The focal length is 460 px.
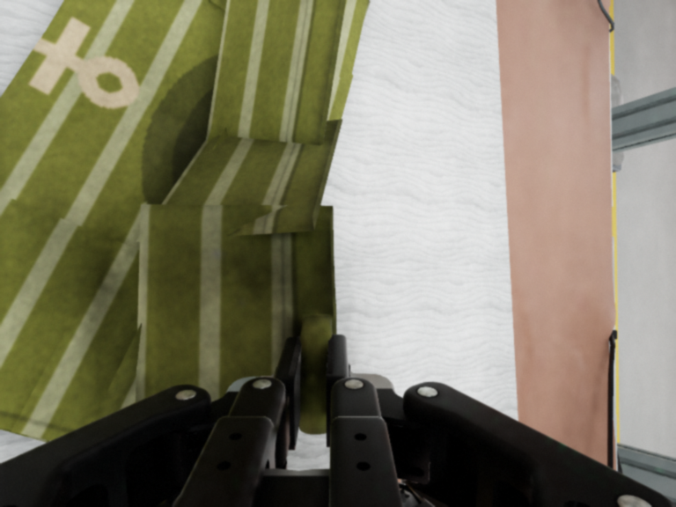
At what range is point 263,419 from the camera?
96 mm

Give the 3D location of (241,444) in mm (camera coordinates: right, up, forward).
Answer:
(-18, -36, 87)

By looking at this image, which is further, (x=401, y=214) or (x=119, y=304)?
(x=401, y=214)

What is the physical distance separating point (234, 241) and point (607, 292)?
62.3 centimetres

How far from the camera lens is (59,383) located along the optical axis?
0.19m

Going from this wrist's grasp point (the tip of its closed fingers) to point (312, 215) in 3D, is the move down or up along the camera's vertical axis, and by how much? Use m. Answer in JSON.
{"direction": "up", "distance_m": 0.054}

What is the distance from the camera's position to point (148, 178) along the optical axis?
0.22 meters

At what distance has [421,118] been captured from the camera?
333 millimetres

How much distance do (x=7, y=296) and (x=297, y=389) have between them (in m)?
0.13

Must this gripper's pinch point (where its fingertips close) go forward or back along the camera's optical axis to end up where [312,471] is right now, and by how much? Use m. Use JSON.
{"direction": "back", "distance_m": 0.075}

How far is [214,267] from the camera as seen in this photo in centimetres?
16.8

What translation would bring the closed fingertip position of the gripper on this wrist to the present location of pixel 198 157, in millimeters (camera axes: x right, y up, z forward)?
(-59, 85, 53)

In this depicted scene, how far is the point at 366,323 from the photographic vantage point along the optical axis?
0.29m

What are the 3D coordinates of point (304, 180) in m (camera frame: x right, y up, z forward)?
(-0.013, 0.030, 0.185)

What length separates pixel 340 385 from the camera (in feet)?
0.39

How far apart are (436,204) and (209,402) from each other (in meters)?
0.25

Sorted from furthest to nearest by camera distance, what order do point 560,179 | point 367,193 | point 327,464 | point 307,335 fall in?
point 560,179 > point 367,193 > point 327,464 > point 307,335

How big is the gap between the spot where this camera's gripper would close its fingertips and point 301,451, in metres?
0.12

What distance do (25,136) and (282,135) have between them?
0.364 ft

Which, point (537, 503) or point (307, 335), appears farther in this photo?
point (307, 335)

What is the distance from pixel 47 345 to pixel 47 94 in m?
0.11

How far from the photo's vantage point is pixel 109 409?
0.519 feet

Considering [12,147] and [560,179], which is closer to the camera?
[12,147]

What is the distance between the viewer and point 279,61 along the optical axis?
0.710ft

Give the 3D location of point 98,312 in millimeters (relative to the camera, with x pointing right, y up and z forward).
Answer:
(-106, -26, 202)

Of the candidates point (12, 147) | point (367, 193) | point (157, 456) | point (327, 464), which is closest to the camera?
point (157, 456)

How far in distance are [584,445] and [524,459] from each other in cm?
60.4
